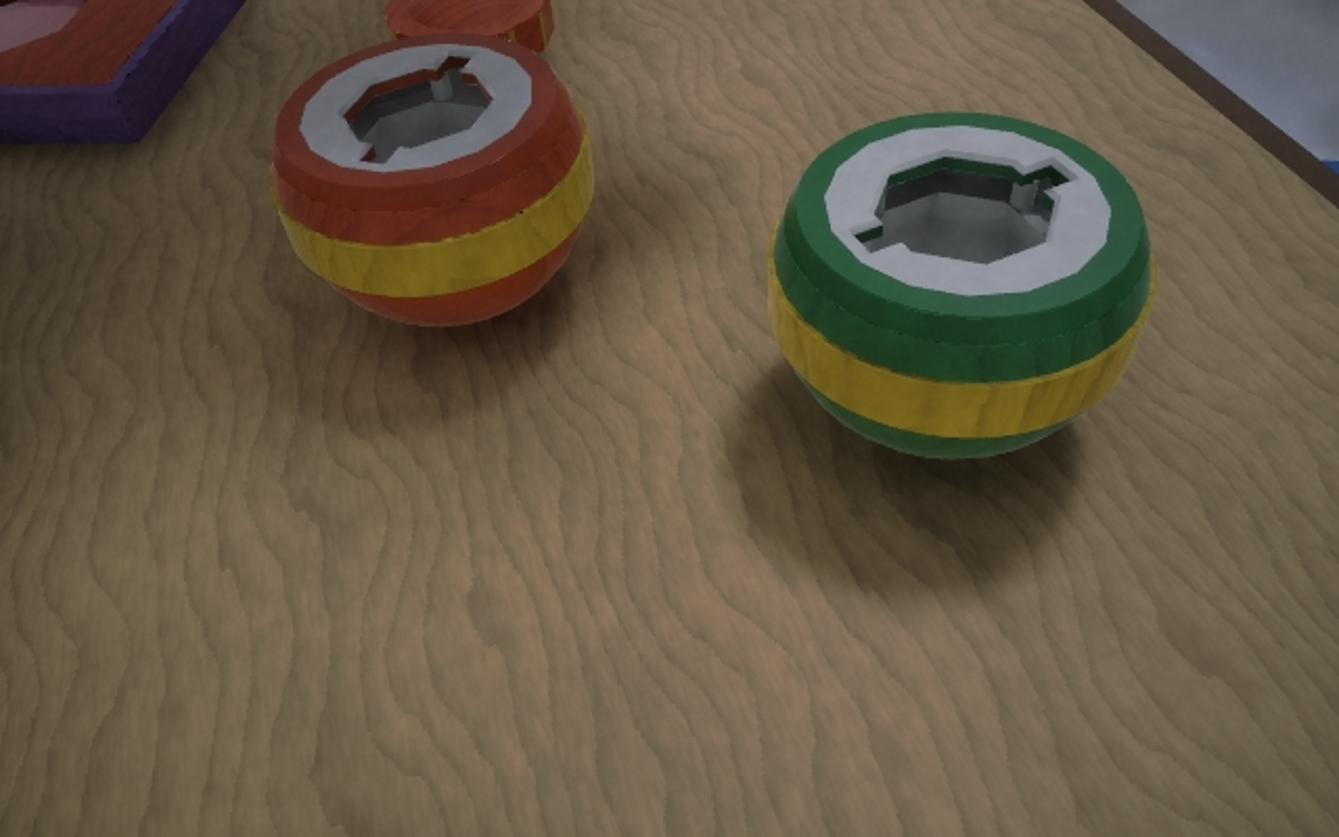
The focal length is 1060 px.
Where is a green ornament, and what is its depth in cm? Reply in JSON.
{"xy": [1040, 291], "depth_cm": 15.8}
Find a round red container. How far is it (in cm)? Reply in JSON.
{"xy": [473, 216], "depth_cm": 19.3}
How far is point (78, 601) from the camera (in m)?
0.191
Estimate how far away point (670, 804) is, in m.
0.158
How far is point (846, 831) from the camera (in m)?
0.154
